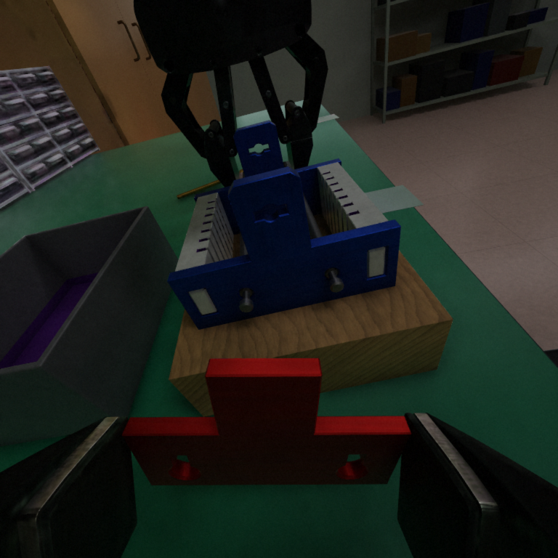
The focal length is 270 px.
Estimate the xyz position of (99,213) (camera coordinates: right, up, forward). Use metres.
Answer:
(-0.281, 0.102, 0.423)

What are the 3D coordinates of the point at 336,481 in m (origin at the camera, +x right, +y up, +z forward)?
(0.014, -0.050, 0.067)

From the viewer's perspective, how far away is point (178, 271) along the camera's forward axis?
119mm

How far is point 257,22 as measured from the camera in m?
0.14

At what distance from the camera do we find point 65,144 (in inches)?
29.67

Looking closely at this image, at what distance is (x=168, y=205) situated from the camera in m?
0.39

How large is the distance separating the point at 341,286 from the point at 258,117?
0.77 m

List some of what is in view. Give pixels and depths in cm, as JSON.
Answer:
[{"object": "white slotted bar", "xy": [210, 224], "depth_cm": 14.6}, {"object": "drawer cabinet", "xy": [47, 138], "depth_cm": 69.3}, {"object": "red plate", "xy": [265, 410], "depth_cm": 5.1}]

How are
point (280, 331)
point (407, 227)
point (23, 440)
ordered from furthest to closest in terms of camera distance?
point (407, 227) > point (23, 440) > point (280, 331)

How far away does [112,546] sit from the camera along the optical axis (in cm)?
5.3

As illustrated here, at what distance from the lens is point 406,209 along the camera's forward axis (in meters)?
0.25

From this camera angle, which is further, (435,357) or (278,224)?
(435,357)

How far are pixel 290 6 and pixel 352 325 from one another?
15.6 centimetres

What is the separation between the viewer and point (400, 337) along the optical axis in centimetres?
11.6

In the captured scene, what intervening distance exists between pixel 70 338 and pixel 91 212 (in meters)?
0.40

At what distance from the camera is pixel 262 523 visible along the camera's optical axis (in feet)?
0.35

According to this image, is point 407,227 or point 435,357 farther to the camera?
point 407,227

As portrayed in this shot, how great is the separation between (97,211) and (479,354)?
515 millimetres
